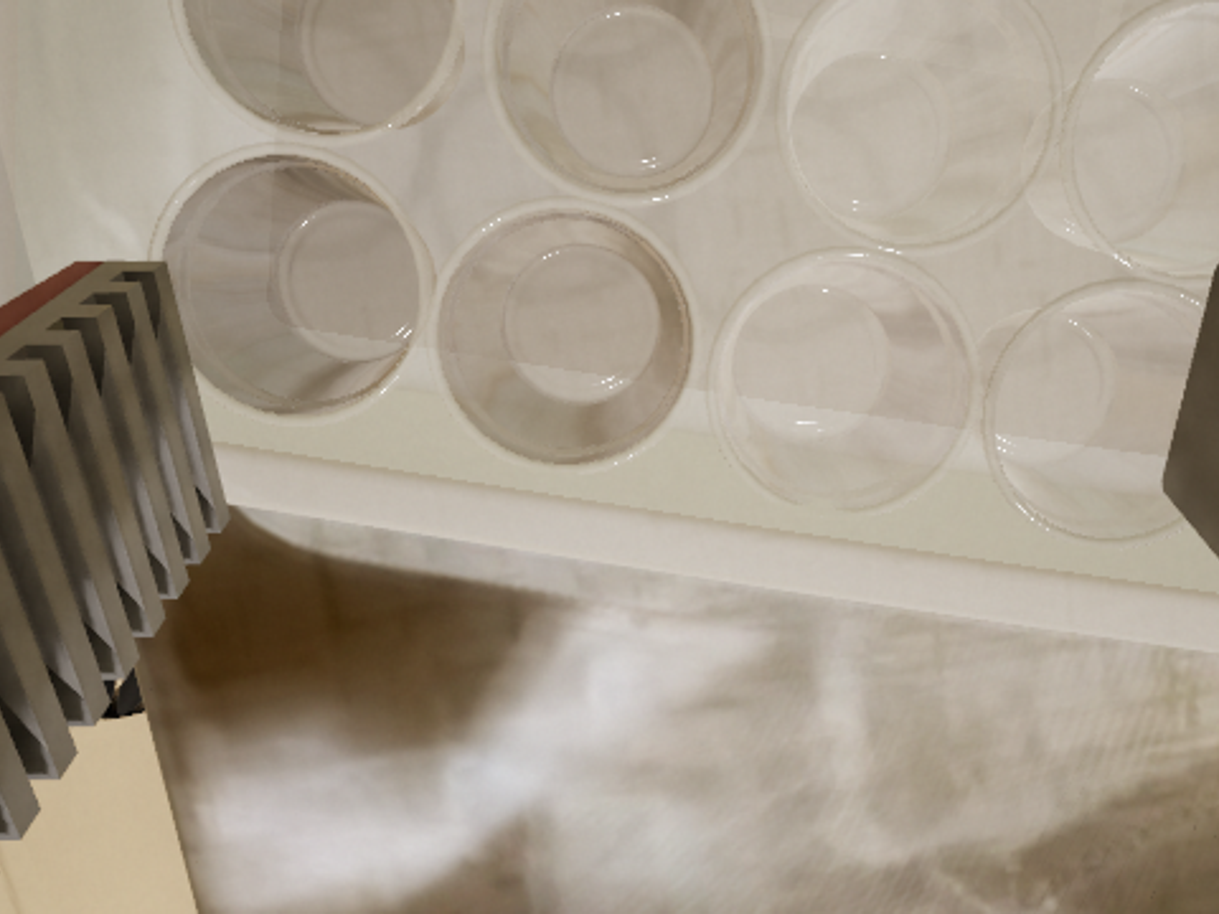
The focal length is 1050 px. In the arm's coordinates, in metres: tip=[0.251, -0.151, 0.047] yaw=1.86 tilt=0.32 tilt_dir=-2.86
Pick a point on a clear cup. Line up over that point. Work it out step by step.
Clear cup: pixel (603, 300)
Going straight down, the gripper lands at: (670, 308)
Offset right in the image ≈ -0.012 m
Offset up in the image ≈ 0.001 m
Image right, in the arm's axes = (cos(yaw), sin(yaw)) = (cos(1.86), sin(1.86)) = (-0.285, 0.958)
Image up, in the arm's axes = (-sin(yaw), cos(yaw)) = (-0.958, -0.285)
Move = offset right * image right + offset up * image up = -0.012 * (-0.285, 0.958) + 0.001 * (-0.958, -0.285) = (0.002, -0.012) m
Goal = tip + move = (0.251, -0.151) + (0.002, -0.012) = (0.253, -0.163) m
Length of the move = sqrt(0.002^2 + (-0.012)^2) = 0.012 m
Lined up before the move (within 0.02 m)? 0.012 < 0.02, so yes
